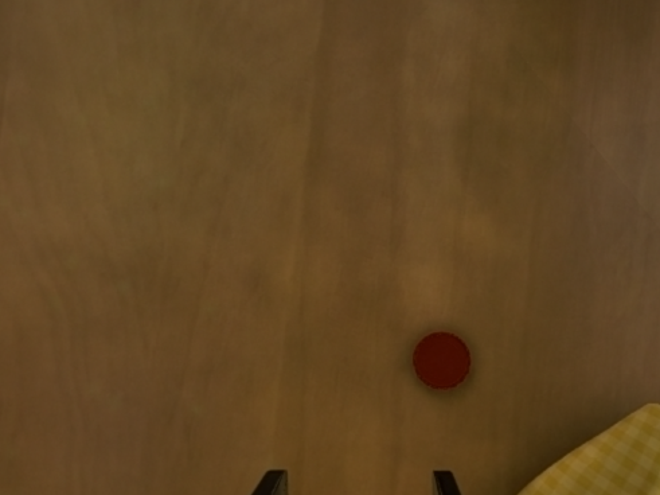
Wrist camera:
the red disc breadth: 32 millimeters.
